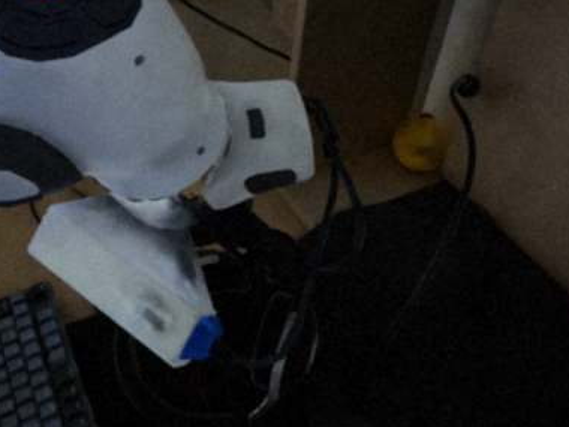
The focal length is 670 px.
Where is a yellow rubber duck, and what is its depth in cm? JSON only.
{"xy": [426, 155], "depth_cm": 99.6}
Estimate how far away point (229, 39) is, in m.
1.26
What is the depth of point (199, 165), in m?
0.37
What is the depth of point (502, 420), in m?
0.72
